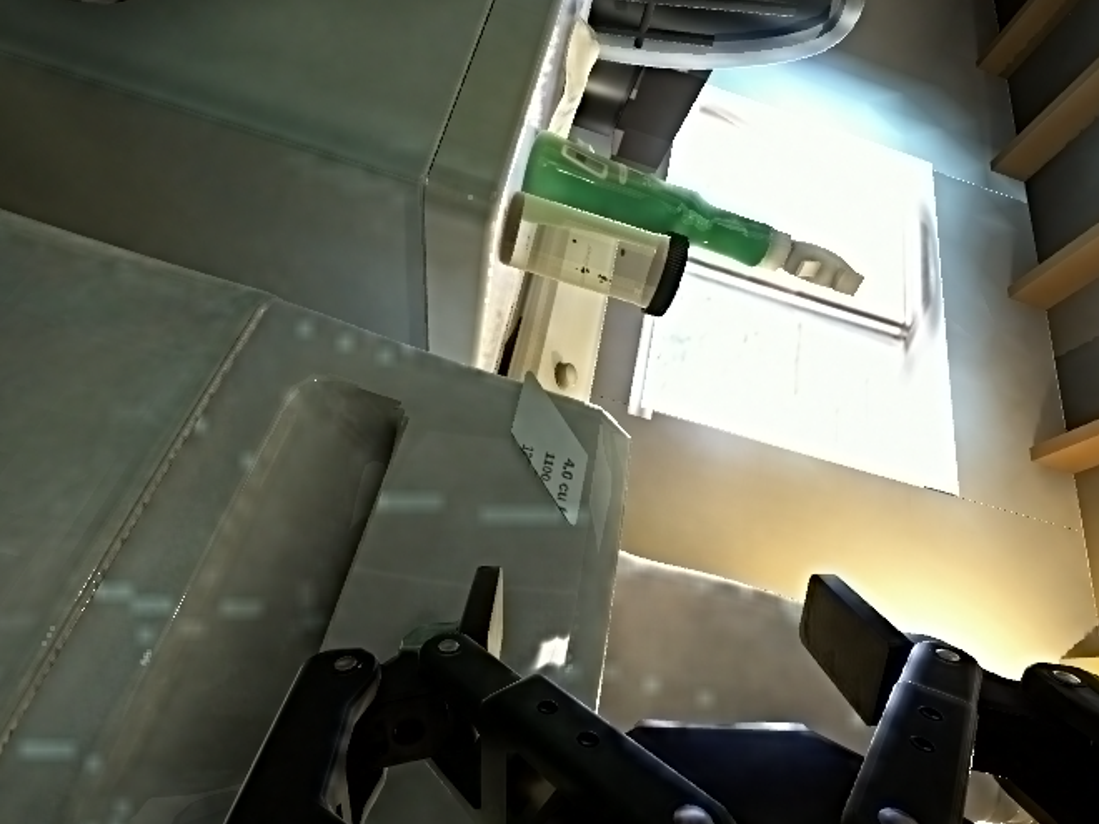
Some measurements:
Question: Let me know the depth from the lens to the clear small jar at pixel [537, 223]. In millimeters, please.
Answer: Roughly 312 mm.

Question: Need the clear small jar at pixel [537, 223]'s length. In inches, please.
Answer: Roughly 3.7 in.

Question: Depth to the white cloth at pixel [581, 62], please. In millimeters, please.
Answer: Roughly 474 mm.

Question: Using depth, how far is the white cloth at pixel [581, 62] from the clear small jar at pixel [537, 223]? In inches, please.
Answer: Roughly 10.8 in.

